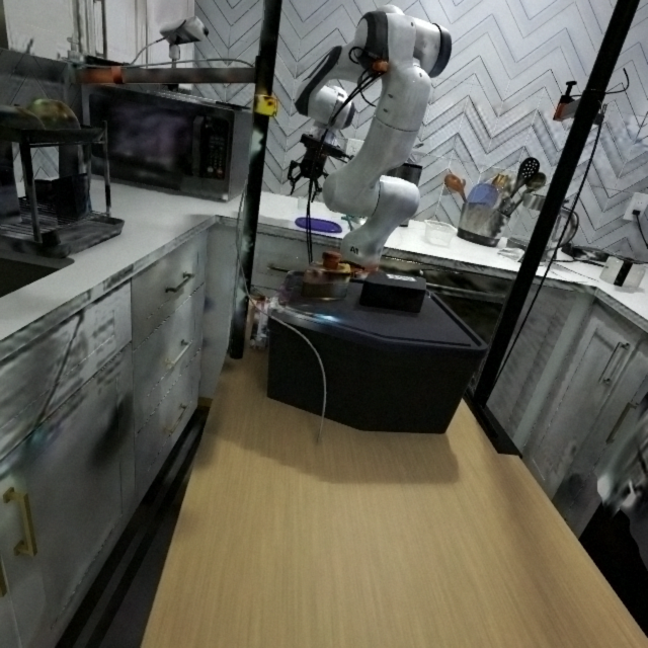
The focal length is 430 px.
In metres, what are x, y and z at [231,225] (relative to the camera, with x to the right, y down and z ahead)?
(-0.323, -0.344, 1.498)

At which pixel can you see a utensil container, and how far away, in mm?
(471, 226), 1789 mm

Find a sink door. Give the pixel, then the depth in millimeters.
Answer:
(81,466), 928 millimeters

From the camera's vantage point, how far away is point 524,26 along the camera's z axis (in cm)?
171.7

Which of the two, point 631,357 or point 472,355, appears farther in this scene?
point 631,357

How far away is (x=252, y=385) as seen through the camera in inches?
35.75

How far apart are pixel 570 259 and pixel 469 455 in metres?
1.388

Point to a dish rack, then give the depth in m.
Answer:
[77,234], 1.007 m

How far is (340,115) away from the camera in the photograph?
4.169ft

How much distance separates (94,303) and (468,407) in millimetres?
826

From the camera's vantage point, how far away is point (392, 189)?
1.065m

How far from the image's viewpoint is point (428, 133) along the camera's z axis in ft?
6.242

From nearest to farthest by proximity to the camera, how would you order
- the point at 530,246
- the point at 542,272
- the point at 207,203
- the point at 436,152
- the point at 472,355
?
1. the point at 472,355
2. the point at 530,246
3. the point at 542,272
4. the point at 207,203
5. the point at 436,152

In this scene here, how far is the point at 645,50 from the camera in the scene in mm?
1717

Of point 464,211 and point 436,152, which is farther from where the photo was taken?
point 436,152

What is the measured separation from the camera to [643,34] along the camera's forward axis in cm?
169.7

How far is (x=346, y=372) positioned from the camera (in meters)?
0.780

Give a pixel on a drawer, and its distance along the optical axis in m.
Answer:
[172,349], 1.363 m

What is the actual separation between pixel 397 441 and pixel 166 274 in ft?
2.547

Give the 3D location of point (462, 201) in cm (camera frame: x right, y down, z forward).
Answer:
(64.7, -57.1, 201.1)

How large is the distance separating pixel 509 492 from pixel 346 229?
44.32 inches
